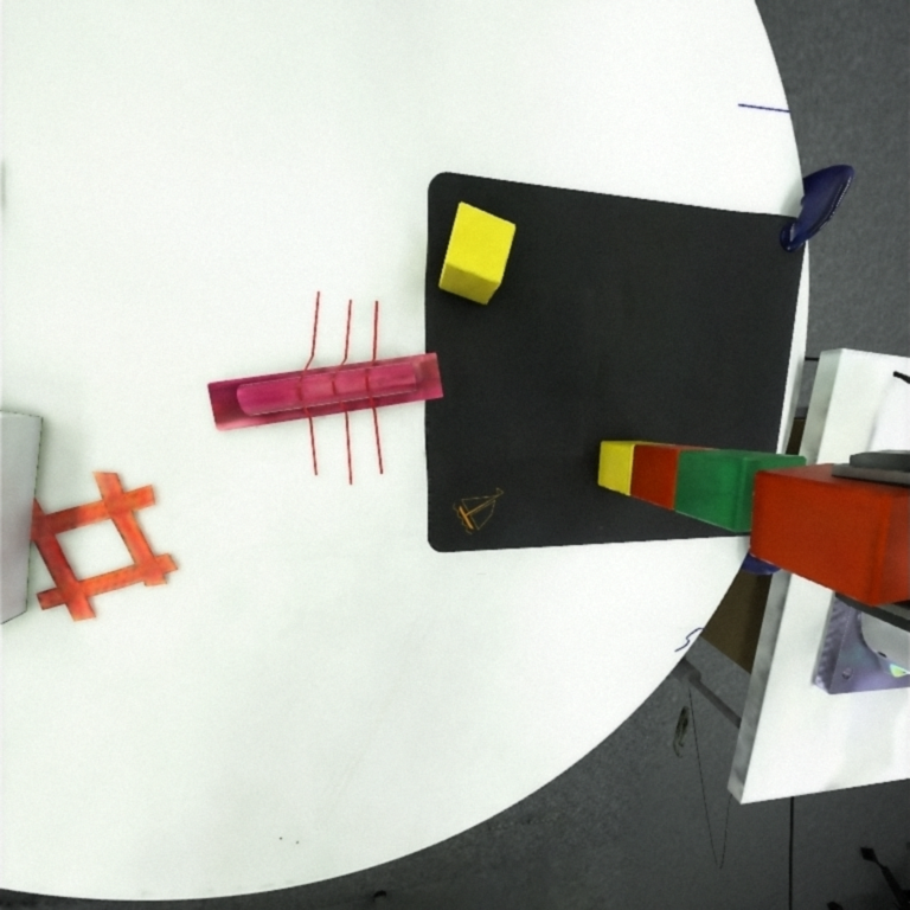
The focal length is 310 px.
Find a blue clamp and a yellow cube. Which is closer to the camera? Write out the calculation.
Blue clamp: pixel (828, 183), depth ~ 32.7 cm
Yellow cube: pixel (467, 255), depth ~ 24.9 cm
Depths: 24.9 < 32.7
Closer: yellow cube
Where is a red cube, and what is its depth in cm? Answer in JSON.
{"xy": [839, 531], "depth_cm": 13.7}
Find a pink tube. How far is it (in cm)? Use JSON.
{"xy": [295, 390], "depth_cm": 26.3}
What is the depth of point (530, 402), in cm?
32.5
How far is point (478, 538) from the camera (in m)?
0.33
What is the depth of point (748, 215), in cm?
33.7
